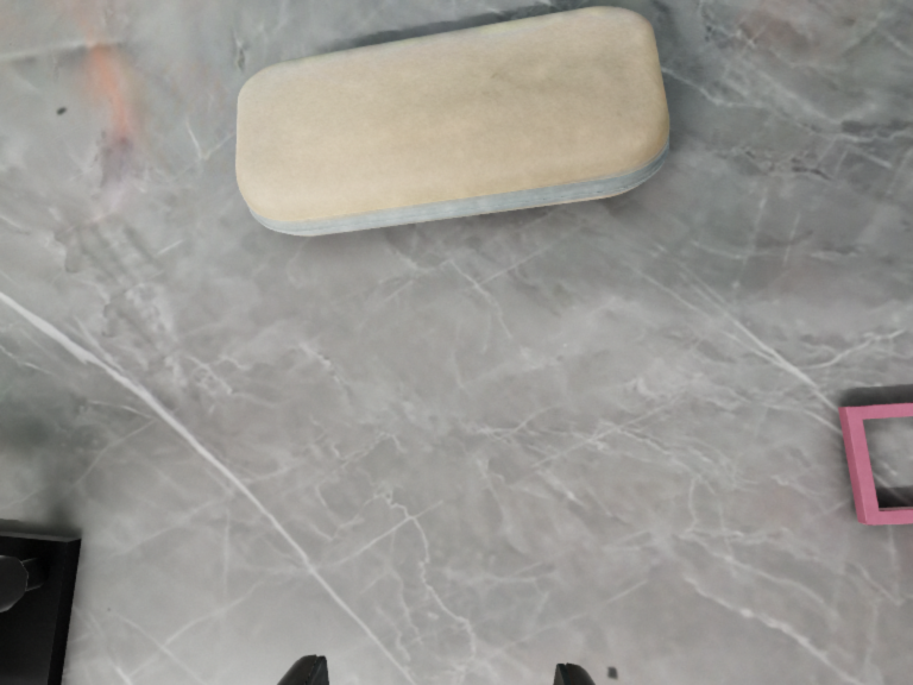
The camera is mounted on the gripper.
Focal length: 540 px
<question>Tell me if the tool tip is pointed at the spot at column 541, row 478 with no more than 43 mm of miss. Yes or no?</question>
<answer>no</answer>
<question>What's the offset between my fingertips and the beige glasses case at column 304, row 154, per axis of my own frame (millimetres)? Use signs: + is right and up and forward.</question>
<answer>(-60, +80, +160)</answer>
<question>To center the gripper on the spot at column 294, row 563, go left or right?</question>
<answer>left</answer>
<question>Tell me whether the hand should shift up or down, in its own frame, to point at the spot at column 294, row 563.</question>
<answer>down</answer>
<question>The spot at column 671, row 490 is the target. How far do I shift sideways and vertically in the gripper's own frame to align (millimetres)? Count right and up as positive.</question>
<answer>(+86, -47)</answer>
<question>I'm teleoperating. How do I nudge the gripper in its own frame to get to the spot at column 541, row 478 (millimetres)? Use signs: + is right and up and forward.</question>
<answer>(+35, -47, +132)</answer>
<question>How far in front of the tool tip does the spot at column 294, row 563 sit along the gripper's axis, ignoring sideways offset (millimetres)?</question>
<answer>126</answer>
